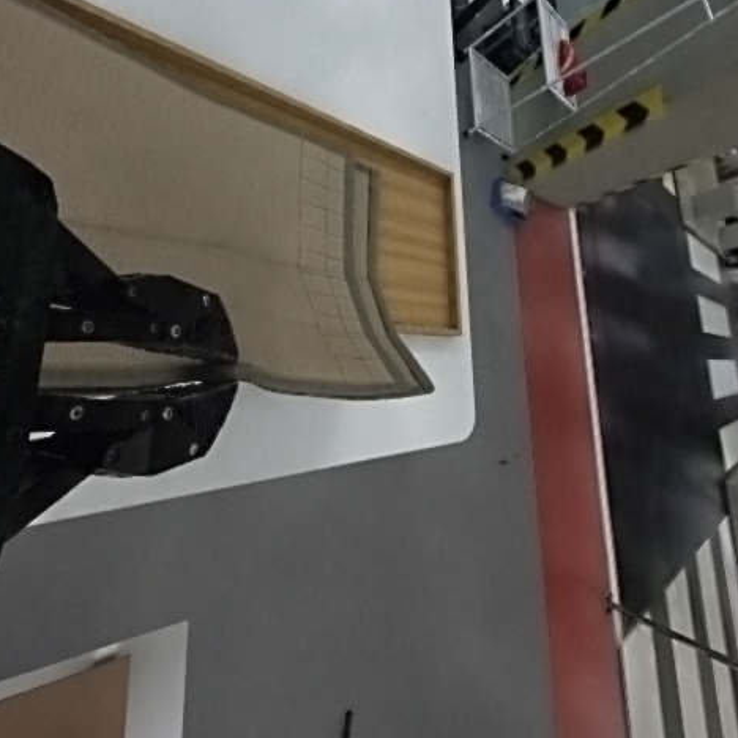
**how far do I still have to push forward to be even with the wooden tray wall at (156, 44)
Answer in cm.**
6.5 centimetres from the fingertips.

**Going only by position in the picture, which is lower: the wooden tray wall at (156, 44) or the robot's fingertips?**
In the picture, the robot's fingertips appear lower than the wooden tray wall at (156, 44).

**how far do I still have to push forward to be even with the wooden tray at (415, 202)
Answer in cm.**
28.1 centimetres from the fingertips.

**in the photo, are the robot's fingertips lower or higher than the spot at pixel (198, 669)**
In the photo, the robot's fingertips appear higher than the spot at pixel (198, 669).

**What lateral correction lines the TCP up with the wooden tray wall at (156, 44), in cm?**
That's 12.2 centimetres to the left.

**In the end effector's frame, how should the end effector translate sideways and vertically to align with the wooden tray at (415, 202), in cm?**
In the tool frame, pointing the fingers straight at the wooden tray at (415, 202) calls for a shift of 13.0 centimetres to the right and 25.3 centimetres up.

